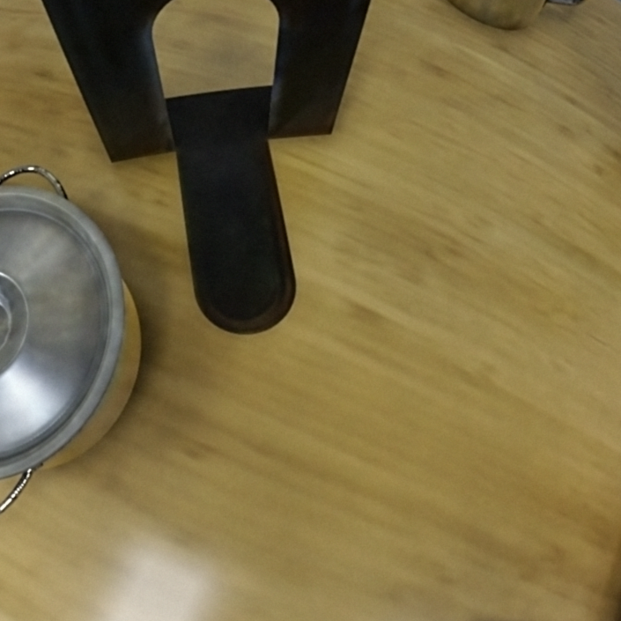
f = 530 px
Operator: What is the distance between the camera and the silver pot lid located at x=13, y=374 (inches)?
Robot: 6.8 in
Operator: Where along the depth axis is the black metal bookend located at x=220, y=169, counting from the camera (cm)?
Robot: 26.4 cm
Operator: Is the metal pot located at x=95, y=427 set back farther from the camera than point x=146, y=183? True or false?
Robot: False
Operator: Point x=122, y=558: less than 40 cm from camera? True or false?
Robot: True
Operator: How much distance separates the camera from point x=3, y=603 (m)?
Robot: 0.192 m
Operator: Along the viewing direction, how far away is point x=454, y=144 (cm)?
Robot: 28.8 cm
